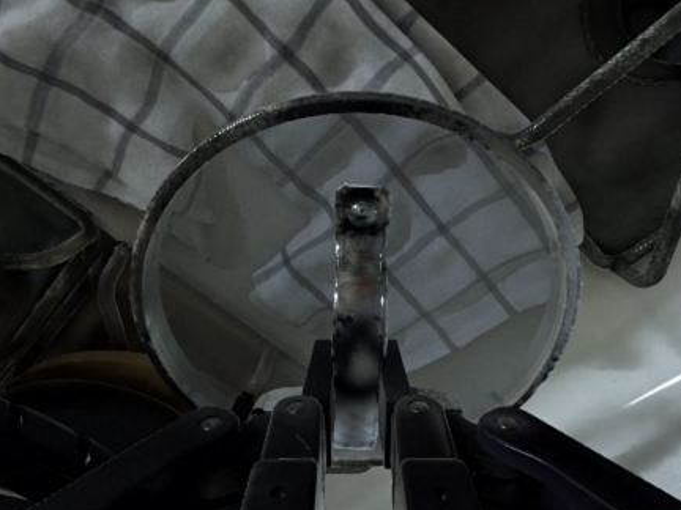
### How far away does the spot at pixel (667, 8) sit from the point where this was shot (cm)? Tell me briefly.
Estimated at 17.5 cm.

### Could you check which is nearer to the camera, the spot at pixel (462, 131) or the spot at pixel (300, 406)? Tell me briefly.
the spot at pixel (300, 406)

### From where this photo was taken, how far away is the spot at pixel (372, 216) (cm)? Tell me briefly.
Estimated at 13.2 cm.

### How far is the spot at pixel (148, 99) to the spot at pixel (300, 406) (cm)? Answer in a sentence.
It's about 16.6 cm.

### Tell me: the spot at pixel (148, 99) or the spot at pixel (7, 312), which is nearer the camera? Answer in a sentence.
The closer one is the spot at pixel (148, 99).

